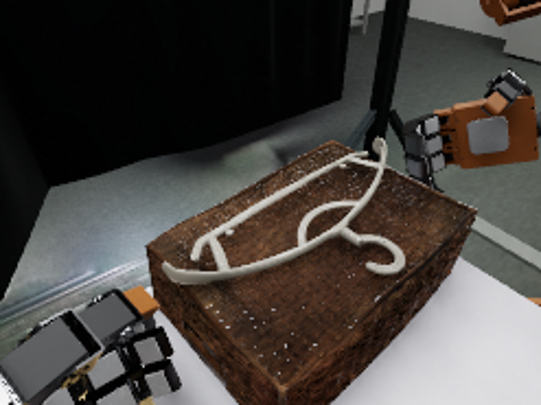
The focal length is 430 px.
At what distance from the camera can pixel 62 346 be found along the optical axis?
0.28 meters

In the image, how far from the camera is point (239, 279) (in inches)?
19.95

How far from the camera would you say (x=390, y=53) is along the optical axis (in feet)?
5.67

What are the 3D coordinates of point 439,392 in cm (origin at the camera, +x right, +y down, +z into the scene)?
(19.6, 22.2, 53.5)

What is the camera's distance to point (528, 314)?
2.064 ft

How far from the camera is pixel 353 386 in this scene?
0.54m

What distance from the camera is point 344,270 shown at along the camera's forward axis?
52.5 centimetres

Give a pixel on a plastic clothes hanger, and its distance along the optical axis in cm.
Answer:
(349, 217), 56.1 cm

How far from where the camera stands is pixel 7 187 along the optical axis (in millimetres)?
1482

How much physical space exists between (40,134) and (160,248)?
1461 millimetres

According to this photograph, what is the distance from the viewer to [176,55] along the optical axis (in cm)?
187.1

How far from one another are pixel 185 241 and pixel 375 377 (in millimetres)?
289

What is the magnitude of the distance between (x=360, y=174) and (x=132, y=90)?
4.913 ft

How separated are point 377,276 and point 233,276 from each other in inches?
6.65

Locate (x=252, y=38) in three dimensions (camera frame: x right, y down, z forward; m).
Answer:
(-0.099, -0.818, 2.054)
